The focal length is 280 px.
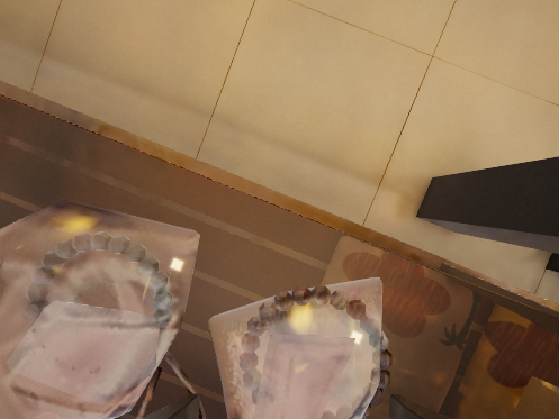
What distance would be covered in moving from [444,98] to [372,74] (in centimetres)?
24.6

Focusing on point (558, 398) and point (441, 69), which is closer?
point (558, 398)

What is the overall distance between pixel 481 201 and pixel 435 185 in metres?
0.259

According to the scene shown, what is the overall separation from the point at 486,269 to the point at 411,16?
2.834 feet

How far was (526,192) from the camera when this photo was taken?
506 mm

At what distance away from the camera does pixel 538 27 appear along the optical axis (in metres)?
0.882

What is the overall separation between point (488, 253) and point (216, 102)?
1.034 metres

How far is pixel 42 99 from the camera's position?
0.467m

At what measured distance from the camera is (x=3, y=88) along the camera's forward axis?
47.1 cm

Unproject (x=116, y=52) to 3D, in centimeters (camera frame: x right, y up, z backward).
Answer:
(-53.9, 52.4, -97.0)

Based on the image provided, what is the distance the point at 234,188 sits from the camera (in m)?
0.453

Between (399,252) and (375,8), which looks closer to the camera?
(399,252)

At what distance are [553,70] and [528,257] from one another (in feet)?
2.004

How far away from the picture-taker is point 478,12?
2.928ft

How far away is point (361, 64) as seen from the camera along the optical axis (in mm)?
922

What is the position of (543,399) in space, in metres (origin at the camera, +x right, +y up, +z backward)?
(0.122, -0.087, -0.125)

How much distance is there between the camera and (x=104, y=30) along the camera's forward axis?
38.18 inches

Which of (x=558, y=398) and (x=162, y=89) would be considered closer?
(x=558, y=398)

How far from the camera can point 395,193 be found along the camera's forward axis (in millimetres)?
931

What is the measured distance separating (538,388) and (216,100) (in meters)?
0.996

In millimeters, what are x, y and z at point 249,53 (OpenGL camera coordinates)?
(-97, 514, -943)

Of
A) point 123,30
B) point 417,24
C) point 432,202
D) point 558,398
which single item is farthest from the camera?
point 123,30

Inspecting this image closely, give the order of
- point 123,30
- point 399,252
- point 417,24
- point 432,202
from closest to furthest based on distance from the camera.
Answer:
point 399,252, point 432,202, point 417,24, point 123,30
